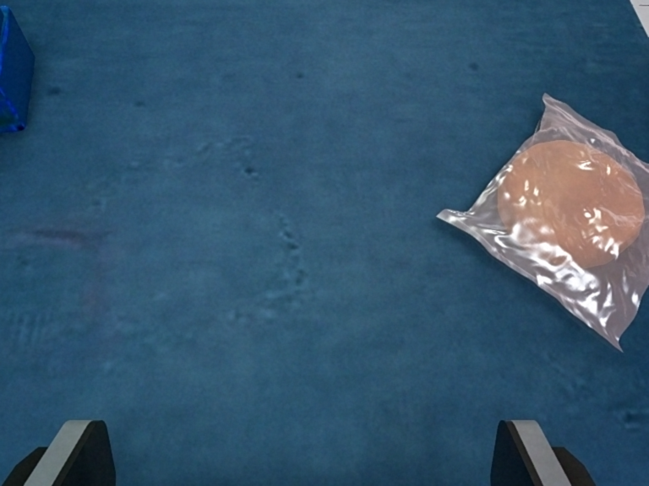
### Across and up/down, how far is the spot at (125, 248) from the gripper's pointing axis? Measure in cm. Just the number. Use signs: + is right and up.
(-9.8, -1.9)

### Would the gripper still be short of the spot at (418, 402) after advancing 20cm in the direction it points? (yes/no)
no

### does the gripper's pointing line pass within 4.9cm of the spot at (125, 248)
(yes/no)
no

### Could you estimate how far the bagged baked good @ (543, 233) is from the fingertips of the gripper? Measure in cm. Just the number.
18.7

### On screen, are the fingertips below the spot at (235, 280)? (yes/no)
yes

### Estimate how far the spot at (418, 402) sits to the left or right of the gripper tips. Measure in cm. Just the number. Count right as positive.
4.8

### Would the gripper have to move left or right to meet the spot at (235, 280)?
left

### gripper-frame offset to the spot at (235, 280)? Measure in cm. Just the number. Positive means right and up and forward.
(-4.0, -3.2, 14.5)

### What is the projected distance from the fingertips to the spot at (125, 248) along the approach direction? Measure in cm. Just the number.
15.6

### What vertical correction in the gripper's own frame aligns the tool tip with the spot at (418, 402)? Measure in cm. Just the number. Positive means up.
-7.3

